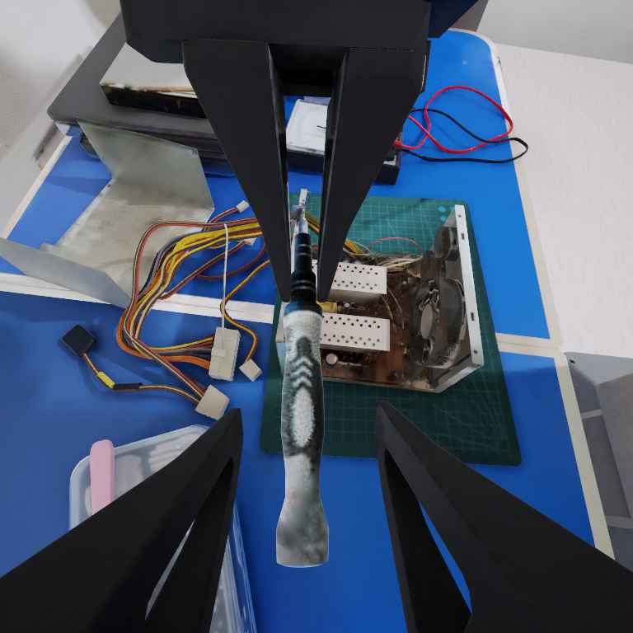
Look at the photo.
Pick the nearer of the precision screwdriver seen at column 302, row 338 and the point at column 185, row 626. -> The point at column 185, row 626
In three-dimensional space, how far apart are the pink plastic brush seen at column 100, row 449 and the bent grey metal cover seen at column 112, row 234? Measure in cm. -> 24.8 cm
Where along the depth axis is the pink plastic brush seen at column 100, row 449, counting from the camera? Measure in cm. -> 20.7 cm
From the point at column 185, row 626, how far is the precision screwdriver seen at column 302, row 338? Measure in cm. -> 8.2 cm
Is distance camera to the bent grey metal cover seen at column 112, row 234 smaller than 60 cm? -> Yes
distance from camera to the point at column 120, row 448? Measure in cm. -> 22.4 cm
Could you estimate how much farther the point at column 419, row 384 is from the camera than the point at column 246, row 65? Measure in cm. -> 22.4 cm
